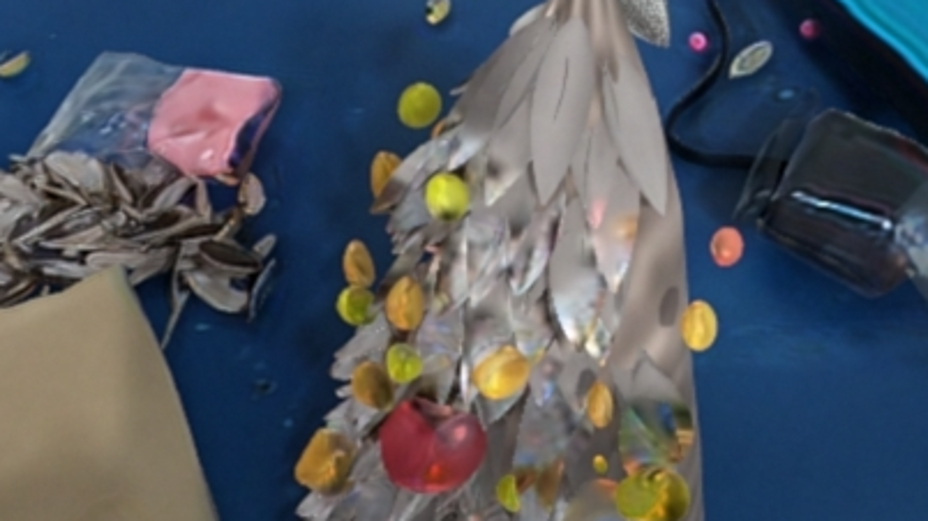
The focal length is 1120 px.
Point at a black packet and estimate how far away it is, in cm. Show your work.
Location: (862, 174)
Edges: (824, 272), (899, 133)
Span in the image = √((899 - 824)² + (272 - 133)²) = 158 px
True span ≈ 4.9 cm
Depth = focal length · true span / span in the image = 1120 · 4.9 / 158 = 34.7 cm
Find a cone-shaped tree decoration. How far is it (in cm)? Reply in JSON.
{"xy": [485, 439], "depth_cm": 17.9}
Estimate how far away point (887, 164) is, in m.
0.35
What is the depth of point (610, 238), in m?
0.16
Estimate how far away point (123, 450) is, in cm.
32.0
